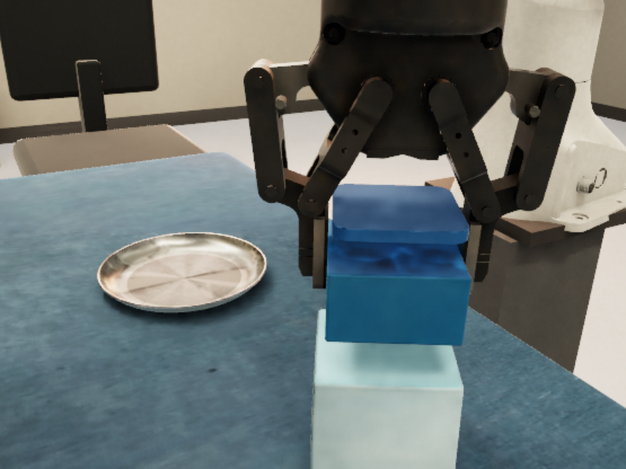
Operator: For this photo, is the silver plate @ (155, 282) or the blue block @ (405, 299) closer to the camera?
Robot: blue block
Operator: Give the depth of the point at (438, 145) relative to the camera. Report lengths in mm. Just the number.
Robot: 259
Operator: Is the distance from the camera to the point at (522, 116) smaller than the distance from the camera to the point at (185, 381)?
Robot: yes
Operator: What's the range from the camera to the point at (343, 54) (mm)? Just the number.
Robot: 245
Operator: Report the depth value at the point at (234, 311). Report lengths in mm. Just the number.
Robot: 466
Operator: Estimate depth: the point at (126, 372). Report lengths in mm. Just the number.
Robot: 395
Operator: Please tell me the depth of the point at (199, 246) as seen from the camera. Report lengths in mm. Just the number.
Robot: 564
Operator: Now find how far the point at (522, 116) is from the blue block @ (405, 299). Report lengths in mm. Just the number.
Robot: 93
